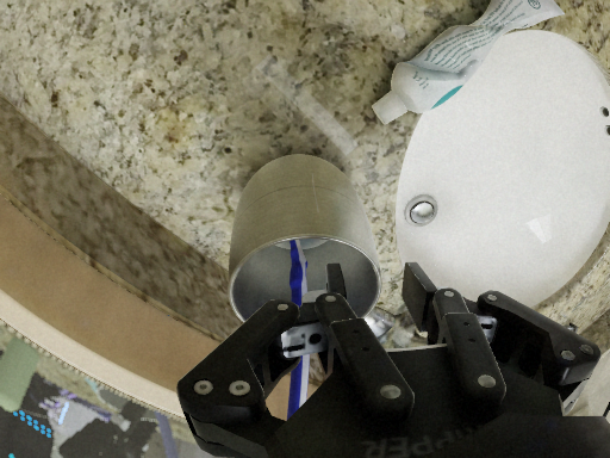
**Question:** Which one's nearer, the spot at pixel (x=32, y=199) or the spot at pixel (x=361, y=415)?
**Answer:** spot at pixel (x=361, y=415)

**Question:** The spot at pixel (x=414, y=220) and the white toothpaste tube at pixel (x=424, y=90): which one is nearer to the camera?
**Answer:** white toothpaste tube at pixel (x=424, y=90)

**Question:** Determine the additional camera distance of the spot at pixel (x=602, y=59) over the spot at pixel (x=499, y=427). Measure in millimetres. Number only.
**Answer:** 142

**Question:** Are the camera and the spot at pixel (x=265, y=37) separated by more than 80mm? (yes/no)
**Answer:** yes

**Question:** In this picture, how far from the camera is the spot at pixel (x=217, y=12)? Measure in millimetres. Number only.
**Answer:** 165

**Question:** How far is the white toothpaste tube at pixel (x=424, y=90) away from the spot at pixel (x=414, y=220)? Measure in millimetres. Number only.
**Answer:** 297

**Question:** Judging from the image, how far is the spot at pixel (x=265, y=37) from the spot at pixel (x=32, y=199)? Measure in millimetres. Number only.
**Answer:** 193

